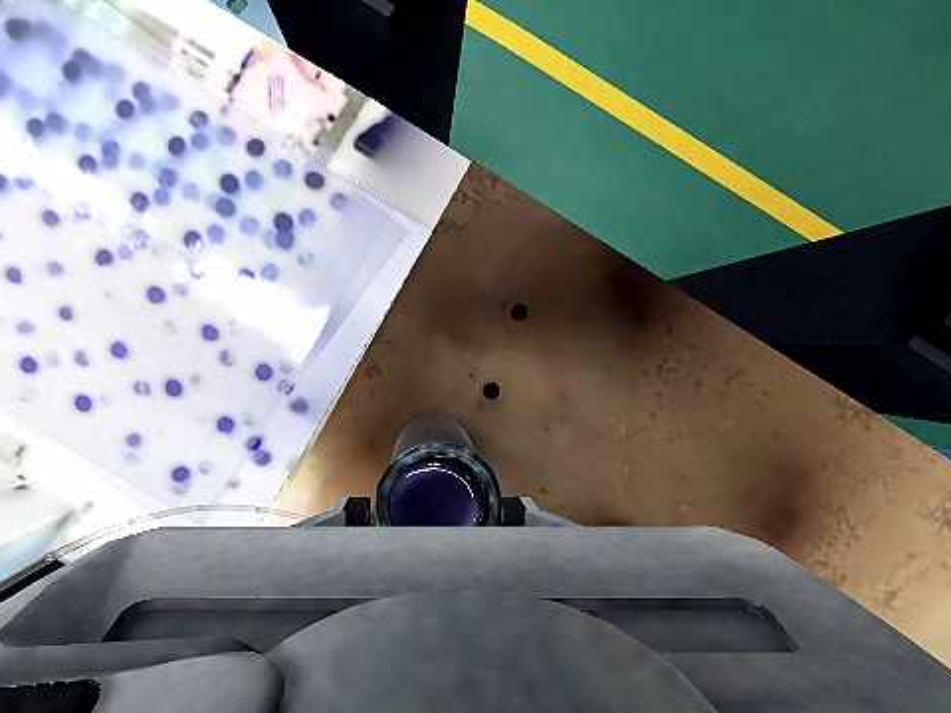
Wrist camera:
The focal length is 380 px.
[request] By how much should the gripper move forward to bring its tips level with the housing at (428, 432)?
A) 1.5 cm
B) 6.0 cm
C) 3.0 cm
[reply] B)
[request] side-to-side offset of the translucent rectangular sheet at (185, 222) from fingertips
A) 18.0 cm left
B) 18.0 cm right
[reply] A)
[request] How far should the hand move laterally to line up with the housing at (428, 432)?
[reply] 0.1 cm left.
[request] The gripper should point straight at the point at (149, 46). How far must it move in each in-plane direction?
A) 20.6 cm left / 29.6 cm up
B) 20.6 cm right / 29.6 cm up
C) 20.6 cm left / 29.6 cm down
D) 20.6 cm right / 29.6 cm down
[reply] A)
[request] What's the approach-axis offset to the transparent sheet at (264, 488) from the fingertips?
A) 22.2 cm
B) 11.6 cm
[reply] B)
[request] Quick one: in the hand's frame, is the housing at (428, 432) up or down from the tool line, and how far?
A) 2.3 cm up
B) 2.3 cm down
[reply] A)
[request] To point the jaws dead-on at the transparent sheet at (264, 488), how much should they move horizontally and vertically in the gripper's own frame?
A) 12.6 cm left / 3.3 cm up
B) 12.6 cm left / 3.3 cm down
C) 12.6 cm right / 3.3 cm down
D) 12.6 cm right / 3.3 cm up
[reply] B)
